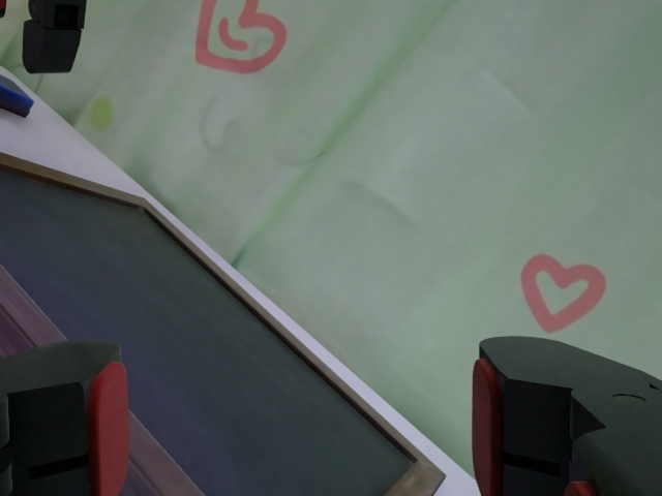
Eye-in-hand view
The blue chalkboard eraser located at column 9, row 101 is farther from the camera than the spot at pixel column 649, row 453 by 54 centimetres.
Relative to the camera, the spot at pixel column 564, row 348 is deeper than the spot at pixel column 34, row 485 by 3 centimetres.
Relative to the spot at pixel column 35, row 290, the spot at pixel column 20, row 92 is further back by 32 centimetres.
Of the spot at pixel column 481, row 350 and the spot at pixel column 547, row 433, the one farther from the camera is the spot at pixel column 481, row 350.
